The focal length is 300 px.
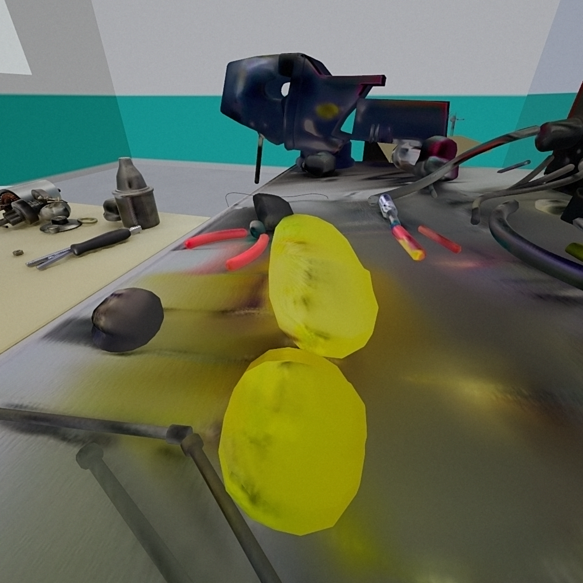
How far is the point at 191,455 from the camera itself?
0.518 feet

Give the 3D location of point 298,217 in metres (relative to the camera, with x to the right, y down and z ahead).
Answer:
(0.009, -0.097, 0.399)

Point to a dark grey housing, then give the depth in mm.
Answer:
[131, 204], 569 mm

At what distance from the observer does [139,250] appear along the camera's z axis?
521mm

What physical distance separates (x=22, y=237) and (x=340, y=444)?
2.292 ft

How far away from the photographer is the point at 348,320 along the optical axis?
21.4 centimetres

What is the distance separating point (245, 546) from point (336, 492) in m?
0.043

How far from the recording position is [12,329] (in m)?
0.342

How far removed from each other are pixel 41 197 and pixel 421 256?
0.726 m

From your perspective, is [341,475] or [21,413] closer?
[341,475]

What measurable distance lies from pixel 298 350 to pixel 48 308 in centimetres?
34.6

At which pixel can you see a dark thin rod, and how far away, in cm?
(230, 510), 13.5 cm

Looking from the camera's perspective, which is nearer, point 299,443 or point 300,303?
point 299,443

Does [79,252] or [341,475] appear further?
[79,252]

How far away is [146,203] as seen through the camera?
583 mm

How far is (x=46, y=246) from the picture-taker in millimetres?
534

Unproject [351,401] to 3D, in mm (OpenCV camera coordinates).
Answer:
(31, 56, 156)

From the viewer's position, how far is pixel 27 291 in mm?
410

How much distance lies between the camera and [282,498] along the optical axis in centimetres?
12.5
